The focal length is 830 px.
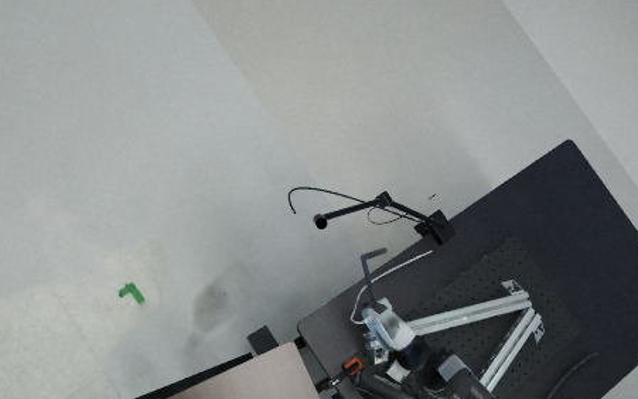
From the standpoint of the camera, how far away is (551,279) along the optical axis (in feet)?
7.337

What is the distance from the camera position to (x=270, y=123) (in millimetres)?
2938

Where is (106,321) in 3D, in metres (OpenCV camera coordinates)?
(-0.661, 0.381, 2.580)

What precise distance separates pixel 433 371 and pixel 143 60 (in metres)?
1.509

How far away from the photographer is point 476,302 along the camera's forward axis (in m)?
2.136

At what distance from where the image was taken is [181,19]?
295.1cm

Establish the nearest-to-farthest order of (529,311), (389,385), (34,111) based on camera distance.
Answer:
(389,385)
(529,311)
(34,111)

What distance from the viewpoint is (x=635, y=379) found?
3.077 meters

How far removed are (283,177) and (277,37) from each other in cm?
54.1

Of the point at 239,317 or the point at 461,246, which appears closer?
the point at 461,246

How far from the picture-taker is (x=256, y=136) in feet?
9.539

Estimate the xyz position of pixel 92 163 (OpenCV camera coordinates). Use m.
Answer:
(-0.741, -0.118, 2.709)

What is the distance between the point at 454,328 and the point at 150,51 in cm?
147.7

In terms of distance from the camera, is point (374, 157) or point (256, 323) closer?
point (256, 323)

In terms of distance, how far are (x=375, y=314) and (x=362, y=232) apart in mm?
980

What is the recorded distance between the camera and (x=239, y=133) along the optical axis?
2.892 meters

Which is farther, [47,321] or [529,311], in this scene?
[47,321]

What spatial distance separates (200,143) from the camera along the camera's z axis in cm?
283.8

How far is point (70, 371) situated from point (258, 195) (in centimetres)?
83.4

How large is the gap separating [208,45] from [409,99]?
776mm

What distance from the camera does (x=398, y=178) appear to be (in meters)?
3.025

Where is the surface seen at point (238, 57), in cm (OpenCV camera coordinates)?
(-28.9, -51.0, 297.4)

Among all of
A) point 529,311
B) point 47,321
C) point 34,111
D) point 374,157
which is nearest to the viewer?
point 529,311
